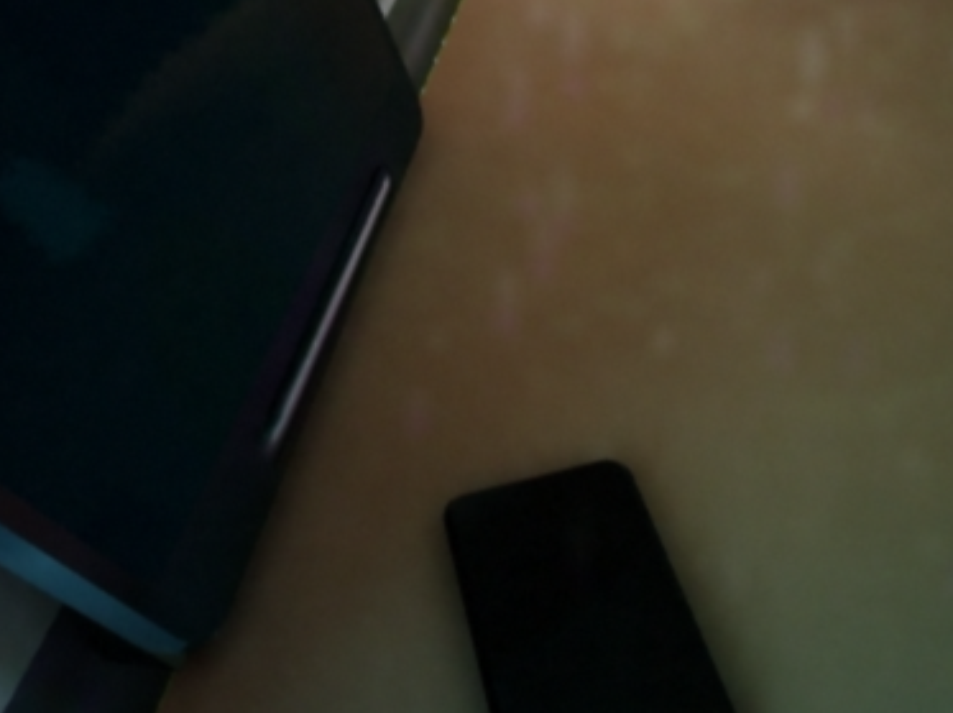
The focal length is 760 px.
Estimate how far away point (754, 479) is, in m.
0.272
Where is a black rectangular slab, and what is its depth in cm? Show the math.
Location: (596, 622)
Edge pixels: (488, 711), (712, 657)
Size in the image = √((712 − 488)² + (711 − 657)²) = 230 px
True size ≈ 6.7 cm
Depth = focal length × true size / size in the image = 760 × 6.7 / 230 = 22.1 cm
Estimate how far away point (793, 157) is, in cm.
38.6
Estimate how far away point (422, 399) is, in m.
0.302
